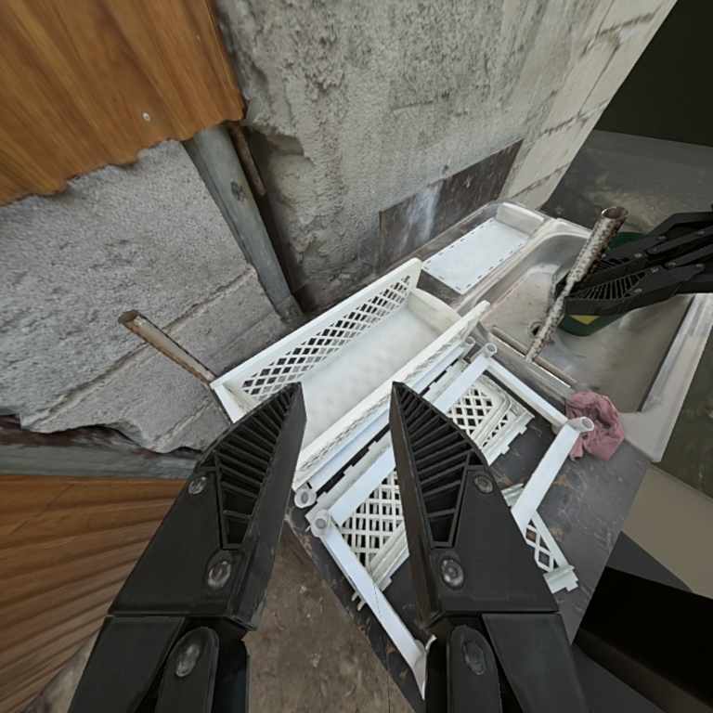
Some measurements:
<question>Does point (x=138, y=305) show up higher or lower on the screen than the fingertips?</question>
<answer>Point (x=138, y=305) is higher in the picture.</answer>
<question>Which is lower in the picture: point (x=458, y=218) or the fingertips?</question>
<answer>In the picture, the fingertips appear lower than point (x=458, y=218).</answer>
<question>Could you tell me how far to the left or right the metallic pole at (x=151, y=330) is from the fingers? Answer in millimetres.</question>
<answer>From here, 171 mm to the left.</answer>
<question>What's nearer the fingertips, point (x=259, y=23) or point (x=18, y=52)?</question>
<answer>That's point (x=18, y=52).</answer>
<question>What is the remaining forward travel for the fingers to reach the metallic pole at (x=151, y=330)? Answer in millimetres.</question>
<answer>90 mm in the pointing direction.</answer>
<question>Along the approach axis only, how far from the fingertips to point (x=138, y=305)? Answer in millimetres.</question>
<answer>220 mm forward.</answer>
